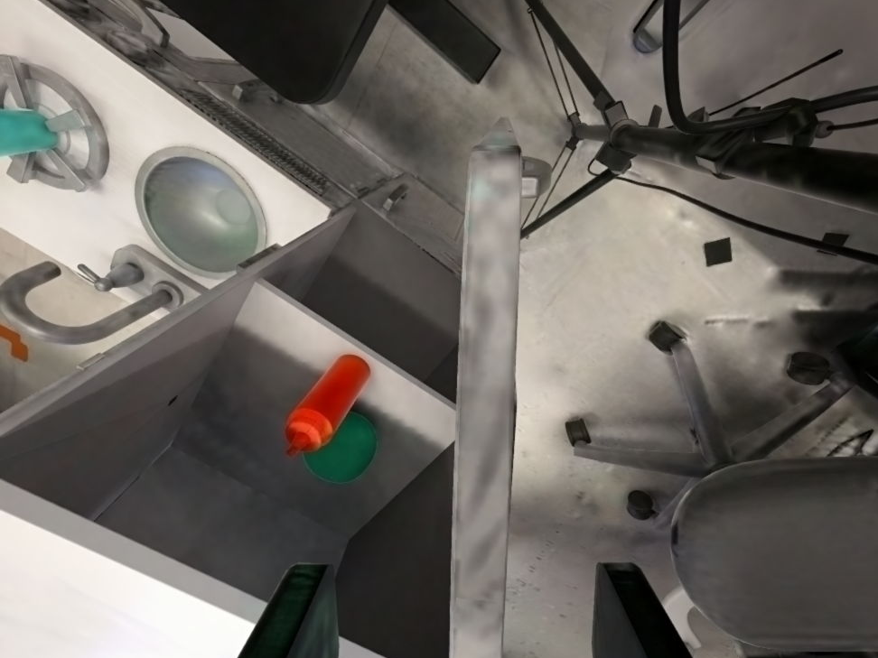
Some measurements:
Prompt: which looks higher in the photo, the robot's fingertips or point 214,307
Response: Point 214,307 is higher in the photo.

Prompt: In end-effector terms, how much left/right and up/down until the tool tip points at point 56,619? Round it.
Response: Shift it 19 cm left and 11 cm down.

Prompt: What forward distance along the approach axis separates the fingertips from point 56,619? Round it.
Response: That'd be 9 cm.

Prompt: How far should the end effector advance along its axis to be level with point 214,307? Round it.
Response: Close to 22 cm.

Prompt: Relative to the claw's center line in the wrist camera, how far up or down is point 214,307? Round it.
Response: 2 cm up.

